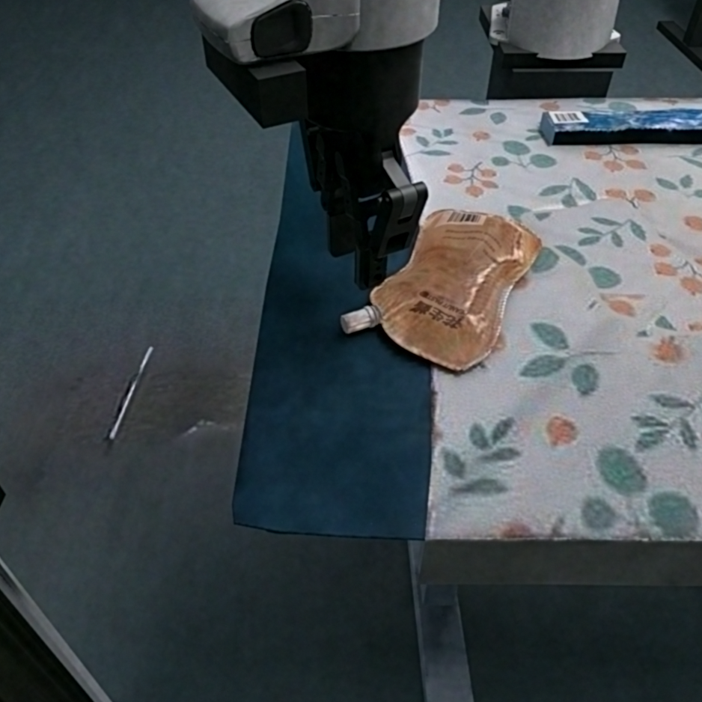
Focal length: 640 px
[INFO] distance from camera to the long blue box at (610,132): 726 millimeters
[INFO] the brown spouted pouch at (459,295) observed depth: 515 millimeters
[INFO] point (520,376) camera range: 486 millimeters
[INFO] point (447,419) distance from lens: 457 millimeters
